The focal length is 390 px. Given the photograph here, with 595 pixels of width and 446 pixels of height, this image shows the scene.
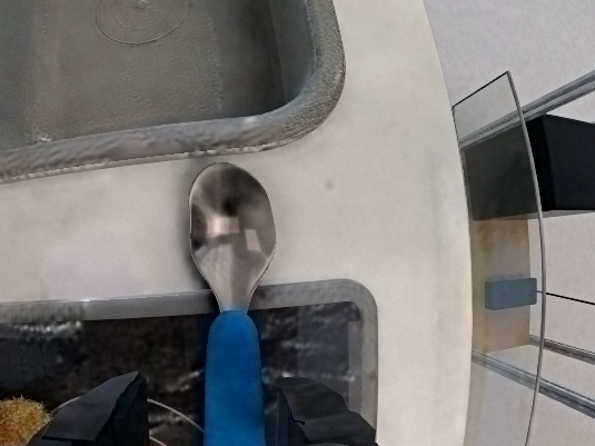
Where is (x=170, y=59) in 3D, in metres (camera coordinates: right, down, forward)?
(-0.070, -0.098, 0.210)

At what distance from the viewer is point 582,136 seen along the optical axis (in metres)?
0.579

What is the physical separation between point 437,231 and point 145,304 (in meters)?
0.117

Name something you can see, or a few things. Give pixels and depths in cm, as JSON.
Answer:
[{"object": "blue handled spoon", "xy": [239, 239], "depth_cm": 13.8}]

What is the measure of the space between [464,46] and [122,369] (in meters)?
1.125

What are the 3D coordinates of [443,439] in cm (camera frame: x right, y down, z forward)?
(6.9, 9.2, 14.8)

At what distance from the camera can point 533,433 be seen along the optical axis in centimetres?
90.4

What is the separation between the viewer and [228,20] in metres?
0.218

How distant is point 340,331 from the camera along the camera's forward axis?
0.460 feet

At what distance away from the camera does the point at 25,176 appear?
0.127m

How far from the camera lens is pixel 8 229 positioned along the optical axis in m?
0.127

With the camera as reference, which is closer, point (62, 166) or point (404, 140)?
point (62, 166)

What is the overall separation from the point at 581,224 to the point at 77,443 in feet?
4.214

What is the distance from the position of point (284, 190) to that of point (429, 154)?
6.3cm

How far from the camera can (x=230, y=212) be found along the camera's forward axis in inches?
5.38

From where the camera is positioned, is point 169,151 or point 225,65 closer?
point 169,151

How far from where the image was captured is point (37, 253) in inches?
5.05

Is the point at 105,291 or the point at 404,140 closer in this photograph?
the point at 105,291
